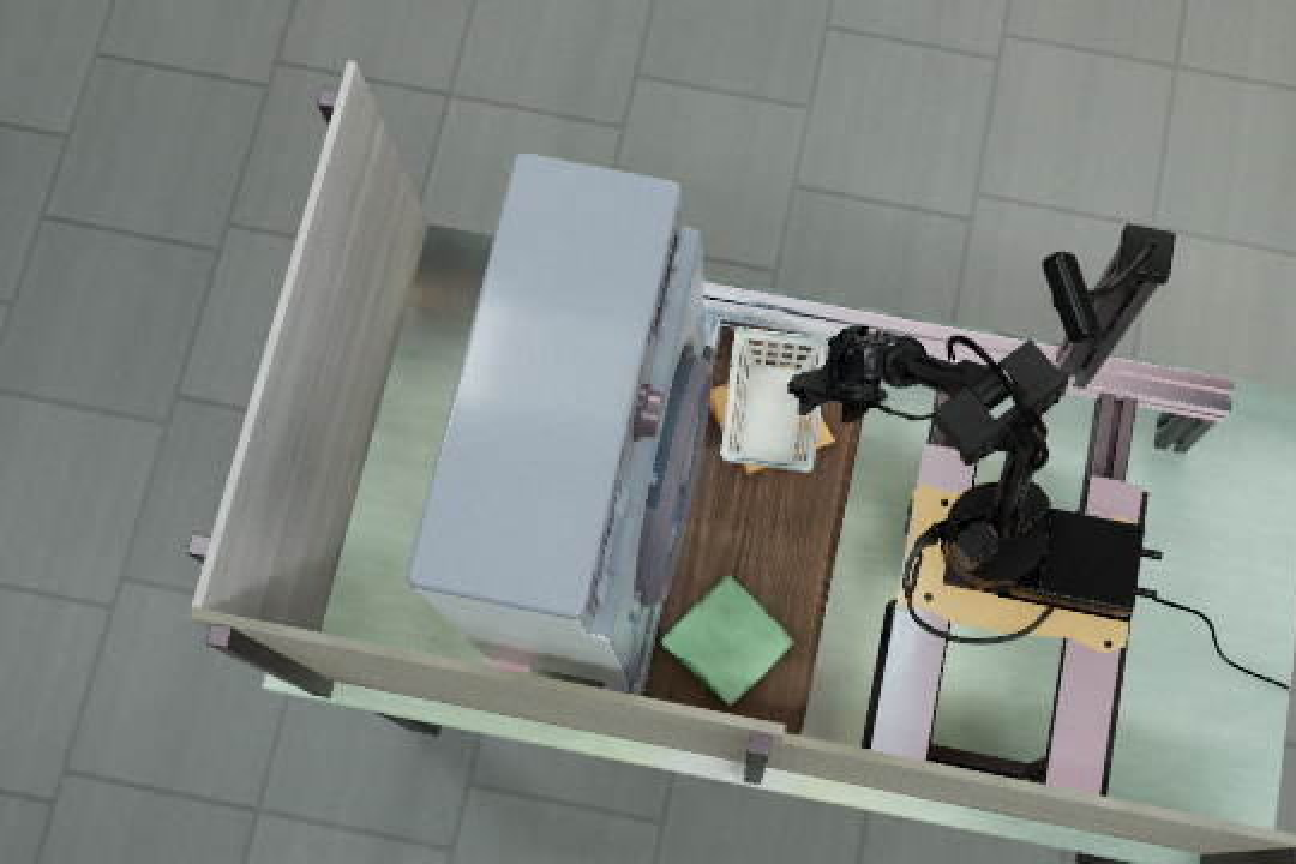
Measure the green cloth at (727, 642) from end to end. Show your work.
Real size ≈ 10.2 cm
Edges: (693, 608), (761, 676)
Size in pixels = sqrt((761 - 693)^2 + (676 - 608)^2) = 96 px
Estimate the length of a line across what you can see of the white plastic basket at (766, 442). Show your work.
Real size ≈ 14.4 cm
Edges: (766, 465), (782, 334)
Size in pixels = sqrt((782 - 766)^2 + (465 - 334)^2) = 132 px
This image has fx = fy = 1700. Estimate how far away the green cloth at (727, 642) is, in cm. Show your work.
Distance = focal length * real size / size in pixels = 1700 * 10.2 / 96 = 180.6 cm
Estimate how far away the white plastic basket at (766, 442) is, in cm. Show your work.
Distance = focal length * real size / size in pixels = 1700 * 14.4 / 132 = 185.5 cm
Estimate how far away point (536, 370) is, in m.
1.378
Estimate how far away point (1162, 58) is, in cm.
295.5
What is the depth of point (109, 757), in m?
2.606
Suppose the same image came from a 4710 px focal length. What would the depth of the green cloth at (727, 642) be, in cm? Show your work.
Distance = focal length * real size / size in pixels = 4710 * 10.2 / 96 = 500.4 cm
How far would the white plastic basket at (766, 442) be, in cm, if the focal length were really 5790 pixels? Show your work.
Distance = focal length * real size / size in pixels = 5790 * 14.4 / 132 = 631.6 cm
